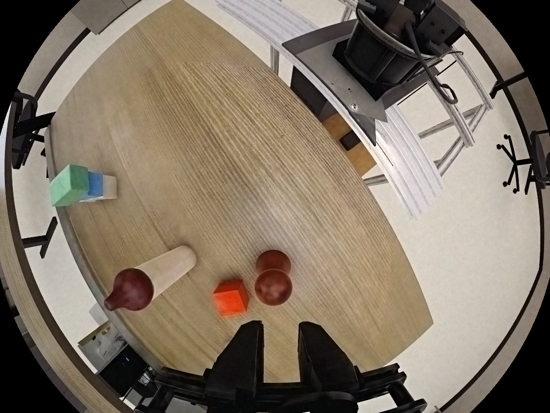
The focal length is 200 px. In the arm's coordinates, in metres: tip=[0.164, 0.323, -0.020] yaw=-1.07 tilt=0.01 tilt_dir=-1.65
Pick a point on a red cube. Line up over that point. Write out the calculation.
Red cube: at (228, 294)
Where the gripper would land: (278, 298)
Gap right in the image: about -0.050 m
Gap up in the image: about -0.021 m (measured in the arm's xy plane; from this camera angle, the point appears above the landing spot)
Image right, in the arm's axes = (cos(yaw), sin(yaw)) = (cos(-1.07), sin(-1.07)) = (0.480, -0.877)
Image up, in the arm's axes = (-sin(yaw), cos(yaw)) = (0.877, 0.480)
Move = gap right * image right + gap up * image up = -0.050 * (0.480, -0.877) + (-0.021) * (0.877, 0.480) = (-0.042, 0.034) m
Goal = tip + move = (0.164, 0.323) + (-0.042, 0.034) = (0.122, 0.357) m
Length of the move = sqrt((-0.042)^2 + 0.034^2) = 0.054 m
Already lined up (within 0.02 m)? 0.054 >= 0.02, so no
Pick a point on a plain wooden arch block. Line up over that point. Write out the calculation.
Plain wooden arch block: at (109, 187)
Where the gripper would land: (278, 298)
Gap right in the image: about -0.218 m
Gap up in the image: about 0.094 m
Image right, in the arm's axes = (cos(yaw), sin(yaw)) = (cos(-1.07), sin(-1.07)) = (0.480, -0.877)
Image up, in the arm's axes = (-sin(yaw), cos(yaw)) = (0.877, 0.480)
Move = gap right * image right + gap up * image up = -0.218 * (0.480, -0.877) + 0.094 * (0.877, 0.480) = (-0.022, 0.236) m
Goal = tip + move = (0.164, 0.323) + (-0.022, 0.236) = (0.142, 0.559) m
Length of the move = sqrt((-0.022)^2 + 0.236^2) = 0.237 m
Already lined up (within 0.02 m)? 0.237 >= 0.02, so no
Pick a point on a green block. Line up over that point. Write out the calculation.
Green block: at (60, 189)
Where the gripper would land: (278, 298)
Gap right in the image: about -0.235 m
Gap up in the image: about 0.089 m
Image right, in the arm's axes = (cos(yaw), sin(yaw)) = (cos(-1.07), sin(-1.07)) = (0.480, -0.877)
Image up, in the arm's axes = (-sin(yaw), cos(yaw)) = (0.877, 0.480)
Move = gap right * image right + gap up * image up = -0.235 * (0.480, -0.877) + 0.089 * (0.877, 0.480) = (-0.035, 0.249) m
Goal = tip + move = (0.164, 0.323) + (-0.035, 0.249) = (0.129, 0.572) m
Length of the move = sqrt((-0.035)^2 + 0.249^2) = 0.251 m
Already lined up (within 0.02 m)? 0.251 >= 0.02, so no
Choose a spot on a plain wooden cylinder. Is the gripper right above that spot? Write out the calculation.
Plain wooden cylinder: at (168, 263)
Where the gripper would land: (278, 298)
Gap right in the image: about -0.097 m
Gap up in the image: about 0.019 m
Image right, in the arm's axes = (cos(yaw), sin(yaw)) = (cos(-1.07), sin(-1.07)) = (0.480, -0.877)
Image up, in the arm's axes = (-sin(yaw), cos(yaw)) = (0.877, 0.480)
Move = gap right * image right + gap up * image up = -0.097 * (0.480, -0.877) + 0.019 * (0.877, 0.480) = (-0.030, 0.094) m
Goal = tip + move = (0.164, 0.323) + (-0.030, 0.094) = (0.134, 0.417) m
Length of the move = sqrt((-0.030)^2 + 0.094^2) = 0.099 m
Lined up (within 0.02 m)? 0.099 >= 0.02, so no
